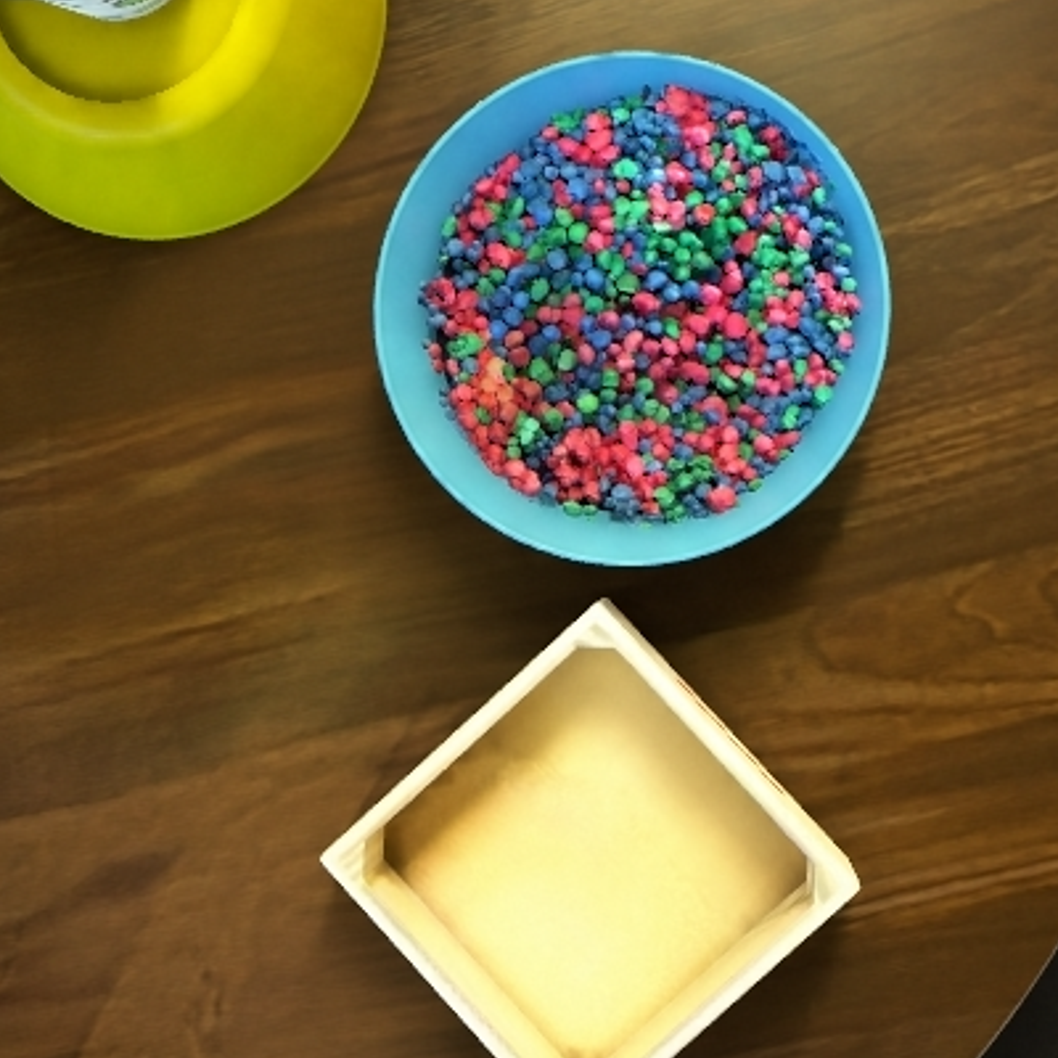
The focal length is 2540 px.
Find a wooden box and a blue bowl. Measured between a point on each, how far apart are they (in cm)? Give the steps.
Wooden box: at (588, 882), depth ≈ 92.2 cm
Blue bowl: at (406, 239), depth ≈ 88.1 cm
Difference across the image ≈ 23.9 cm
Depth difference = 92.2 - 88.1 = 4.1 cm
Distance = √(difference across the image² + depth difference²) = √(23.9² + 4.1²) = 24.2 cm
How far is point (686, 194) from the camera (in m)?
0.883
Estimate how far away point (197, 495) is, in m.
0.950
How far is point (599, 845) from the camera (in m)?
0.921
